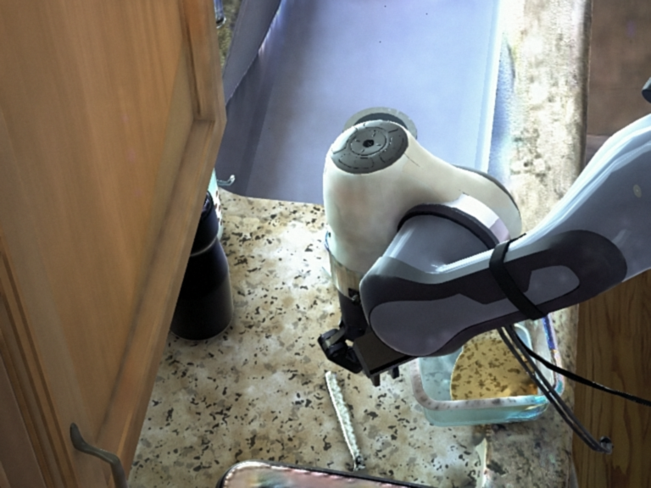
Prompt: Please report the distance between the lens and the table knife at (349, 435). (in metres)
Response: ~1.549 meters

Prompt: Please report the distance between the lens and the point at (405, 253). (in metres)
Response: ~1.180 meters

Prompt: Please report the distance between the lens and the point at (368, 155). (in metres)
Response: ~1.210 meters

